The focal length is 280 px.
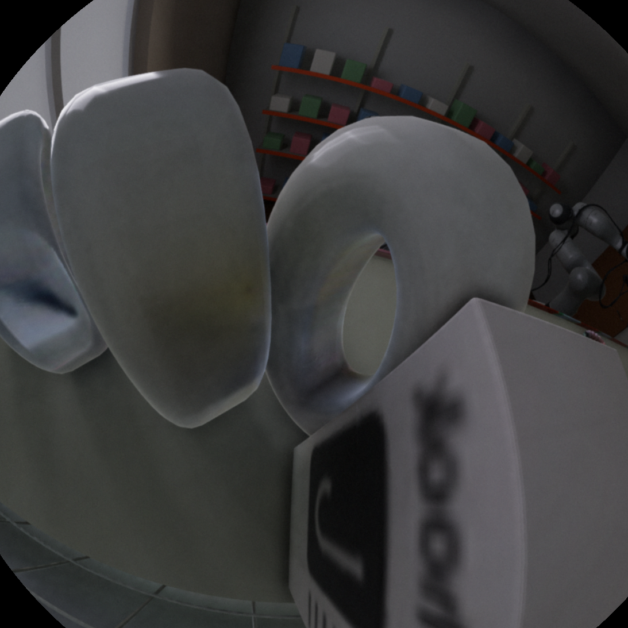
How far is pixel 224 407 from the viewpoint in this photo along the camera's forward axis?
0.097 meters

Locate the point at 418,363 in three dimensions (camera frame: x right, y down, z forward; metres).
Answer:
(0.017, 0.008, 0.042)

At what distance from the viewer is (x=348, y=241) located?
0.072 meters

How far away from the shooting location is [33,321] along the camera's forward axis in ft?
0.250

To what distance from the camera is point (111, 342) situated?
5.0cm

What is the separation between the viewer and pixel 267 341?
0.083m

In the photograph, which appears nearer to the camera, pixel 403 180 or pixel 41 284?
pixel 403 180

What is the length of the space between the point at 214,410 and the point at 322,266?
6.3cm

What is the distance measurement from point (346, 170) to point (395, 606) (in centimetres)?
8.2

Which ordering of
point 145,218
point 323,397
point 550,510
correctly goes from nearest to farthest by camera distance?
point 550,510 → point 145,218 → point 323,397

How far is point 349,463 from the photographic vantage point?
0.204 feet

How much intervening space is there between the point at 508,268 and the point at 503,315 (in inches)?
0.64

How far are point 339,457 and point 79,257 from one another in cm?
7.9

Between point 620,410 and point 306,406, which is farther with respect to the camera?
point 306,406

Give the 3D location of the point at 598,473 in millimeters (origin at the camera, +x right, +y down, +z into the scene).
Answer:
(39, 22, 19)

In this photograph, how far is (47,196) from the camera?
0.298 feet

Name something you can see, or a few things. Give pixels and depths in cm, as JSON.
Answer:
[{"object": "glossy white ring", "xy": [142, 161], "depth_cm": 3.8}]

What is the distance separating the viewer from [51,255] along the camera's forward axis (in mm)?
75
